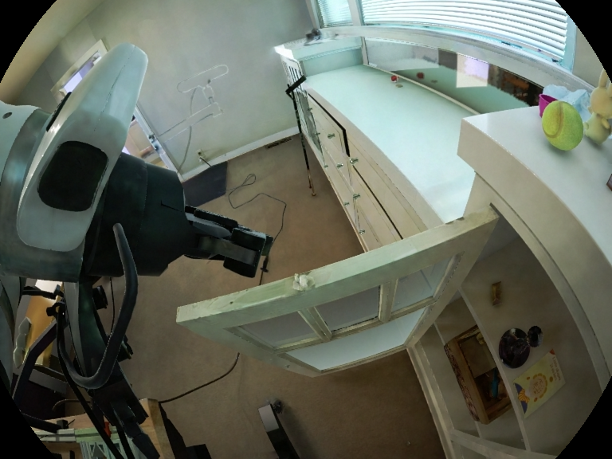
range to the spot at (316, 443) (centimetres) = 76.1
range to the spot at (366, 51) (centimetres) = 113.7
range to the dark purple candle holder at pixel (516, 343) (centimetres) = 30.9
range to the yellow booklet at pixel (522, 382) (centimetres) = 26.8
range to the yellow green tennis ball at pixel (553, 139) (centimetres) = 15.2
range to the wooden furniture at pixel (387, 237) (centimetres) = 82.4
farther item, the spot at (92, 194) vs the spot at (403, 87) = spot at (403, 87)
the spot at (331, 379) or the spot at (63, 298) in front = spot at (63, 298)
